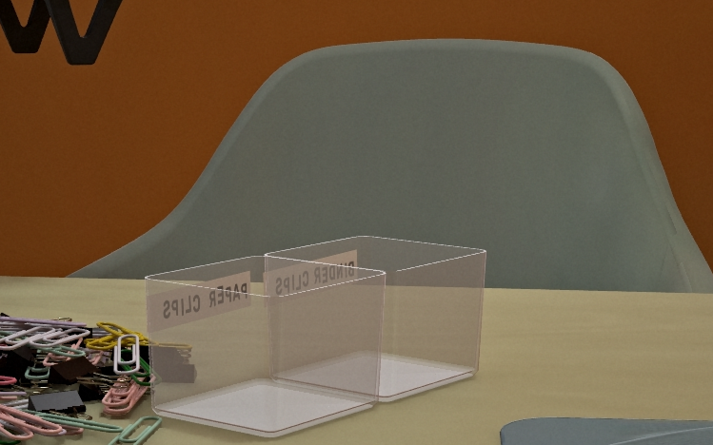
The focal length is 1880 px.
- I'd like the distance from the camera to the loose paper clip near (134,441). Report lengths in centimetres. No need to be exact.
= 70
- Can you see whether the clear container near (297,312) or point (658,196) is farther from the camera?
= point (658,196)
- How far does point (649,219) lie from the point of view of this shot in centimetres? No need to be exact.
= 170
